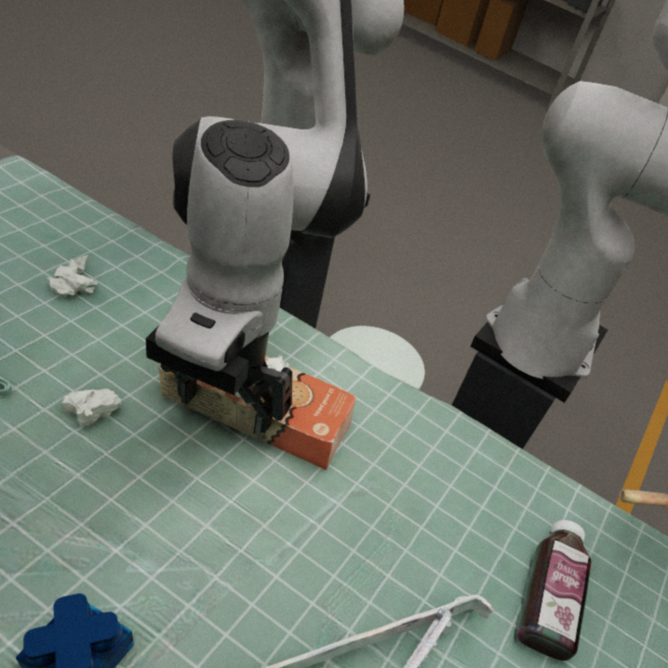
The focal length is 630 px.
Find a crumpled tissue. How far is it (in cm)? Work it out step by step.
Location: (90, 402)
Opposite edges: (70, 413), (115, 394)
Apparent size = sqrt((115 - 70)^2 + (413 - 394)^2) = 49 px
Physical size: about 5.7 cm
Depth = focal length * physical size / apparent size = 630 * 5.7 / 49 = 73.3 cm
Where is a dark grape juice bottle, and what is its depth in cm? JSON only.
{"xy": [539, 628], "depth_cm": 65.7}
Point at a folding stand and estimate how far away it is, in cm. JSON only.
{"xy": [411, 665], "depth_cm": 57.7}
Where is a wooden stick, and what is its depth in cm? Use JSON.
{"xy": [655, 501], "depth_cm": 63.6}
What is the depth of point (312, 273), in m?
1.183
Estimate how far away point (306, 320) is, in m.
1.282
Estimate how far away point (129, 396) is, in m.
0.763
